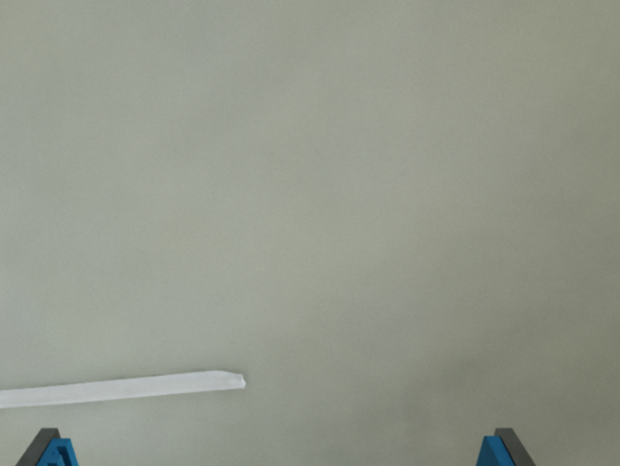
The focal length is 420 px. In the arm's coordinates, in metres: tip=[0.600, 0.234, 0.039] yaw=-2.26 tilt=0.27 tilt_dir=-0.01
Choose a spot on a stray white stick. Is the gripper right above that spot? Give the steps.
Stray white stick: pixel (8, 399)
Spot straight below the gripper: (318, 307)
Offset right in the picture: about -0.164 m
Offset up in the picture: about -0.062 m
Picture right, in the arm's axes = (cos(yaw), sin(yaw)) = (cos(-2.26), sin(-2.26)) = (-0.636, -0.772)
Picture up, in the arm's axes = (-sin(yaw), cos(yaw)) = (0.772, -0.636)
Move = offset right * picture right + offset up * picture up = -0.164 * (-0.636, -0.772) + (-0.062) * (0.772, -0.636) = (0.056, 0.166) m
New position = tip + move = (0.600, 0.234) + (0.056, 0.166) = (0.656, 0.400) m
Length of the move = sqrt(0.056^2 + 0.166^2) = 0.175 m
Lined up (within 0.02 m)? 0.175 >= 0.02, so no
